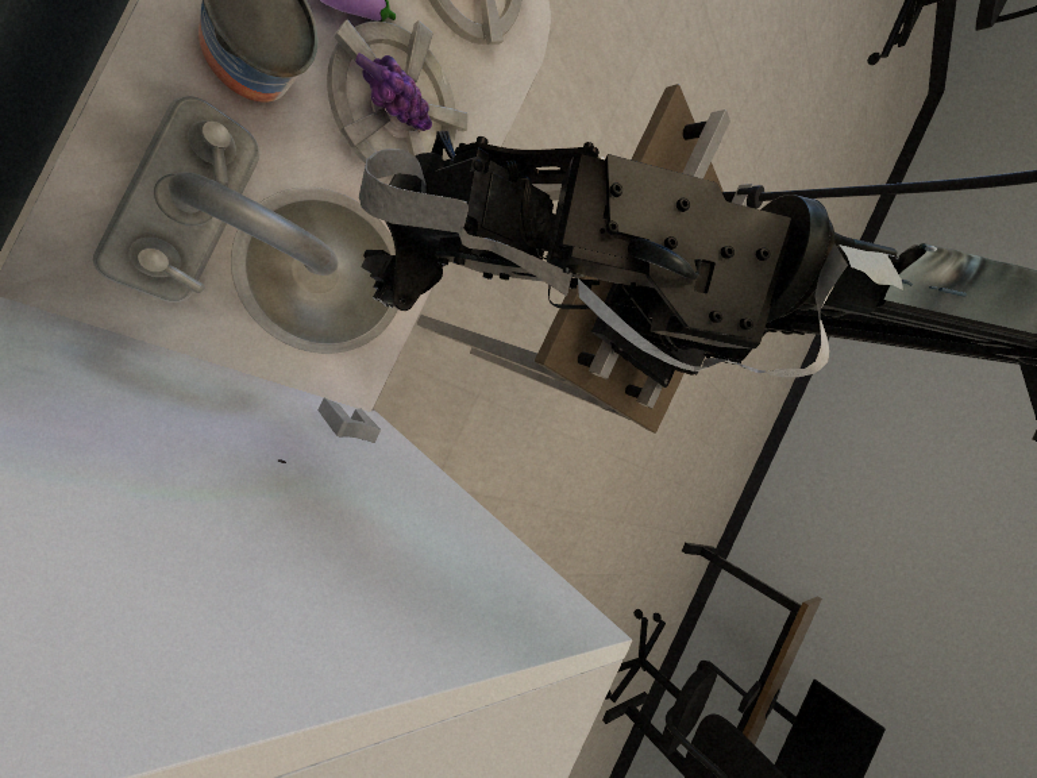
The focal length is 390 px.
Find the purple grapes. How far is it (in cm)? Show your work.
Pixel: (412, 112)
Opposite edges: (377, 106), (408, 76)
Span in the image = sqrt((408 - 377)^2 + (106 - 76)^2) = 43 px
Physical span ≈ 3.8 cm
Distance from the camera = focal length * physical span / span in the image = 390 * 3.8 / 43 = 34.5 cm
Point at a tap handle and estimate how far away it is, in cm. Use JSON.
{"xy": [153, 254], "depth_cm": 27.5}
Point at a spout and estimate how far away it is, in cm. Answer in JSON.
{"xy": [220, 201], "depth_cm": 21.9}
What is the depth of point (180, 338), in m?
0.345
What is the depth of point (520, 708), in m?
0.160
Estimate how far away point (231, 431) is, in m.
0.239
